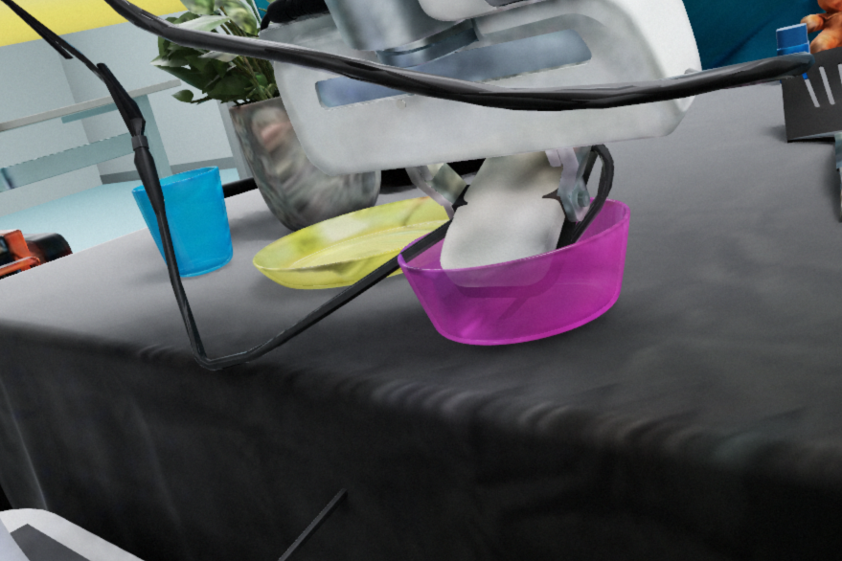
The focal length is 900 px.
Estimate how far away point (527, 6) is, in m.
0.344
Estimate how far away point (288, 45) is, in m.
0.222
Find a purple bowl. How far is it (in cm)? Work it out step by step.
Pixel: (534, 314)
Endpoints: (421, 305), (625, 256)
Apparent size = sqrt((625 - 421)**2 + (305 - 256)**2) = 210 px
Actual size ~ 10.0 cm
Distance from the camera = focal length * actual size / apparent size = 900 * 10.0 / 210 = 42.9 cm
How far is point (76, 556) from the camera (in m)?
0.609
